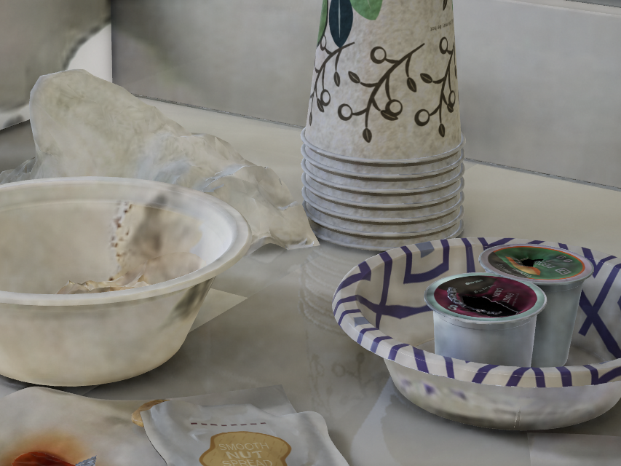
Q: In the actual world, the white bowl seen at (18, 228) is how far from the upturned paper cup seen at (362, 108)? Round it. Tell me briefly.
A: Best guess: 19 cm.
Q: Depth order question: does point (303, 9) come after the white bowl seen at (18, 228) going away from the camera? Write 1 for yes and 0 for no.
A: 1
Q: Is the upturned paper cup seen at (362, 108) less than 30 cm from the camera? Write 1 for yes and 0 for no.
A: 0
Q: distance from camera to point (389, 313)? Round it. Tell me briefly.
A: 73 cm, roughly.
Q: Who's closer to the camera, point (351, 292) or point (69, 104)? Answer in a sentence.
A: That would be point (351, 292).
